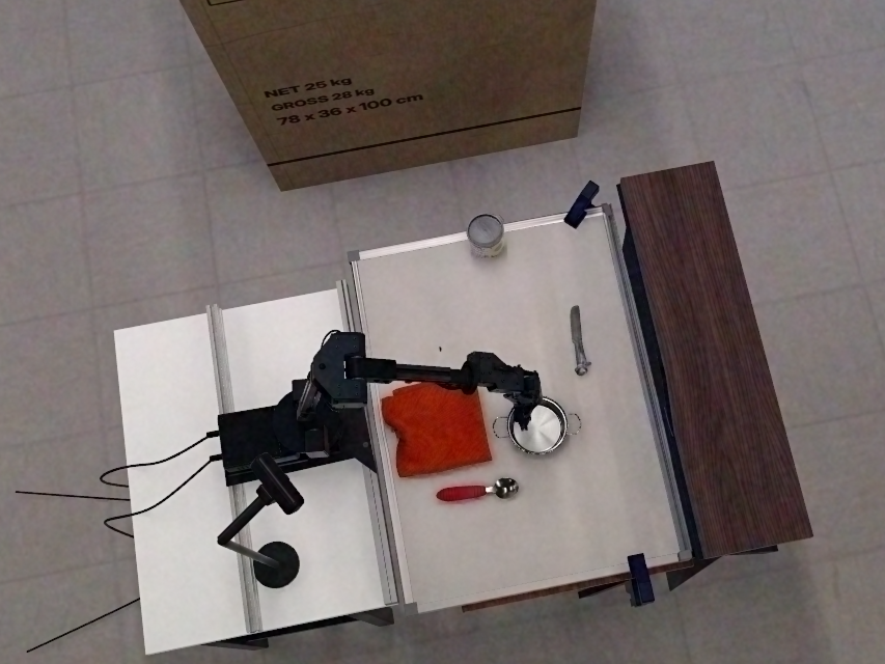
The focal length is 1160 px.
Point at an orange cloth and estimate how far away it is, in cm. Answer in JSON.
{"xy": [453, 439], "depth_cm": 193.1}
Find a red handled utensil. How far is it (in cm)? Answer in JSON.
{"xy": [506, 488], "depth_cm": 191.4}
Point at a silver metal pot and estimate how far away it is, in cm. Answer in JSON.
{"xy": [543, 438], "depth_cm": 193.7}
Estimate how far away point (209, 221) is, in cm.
285.2
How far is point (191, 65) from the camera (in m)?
2.977
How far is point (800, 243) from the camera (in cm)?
281.4
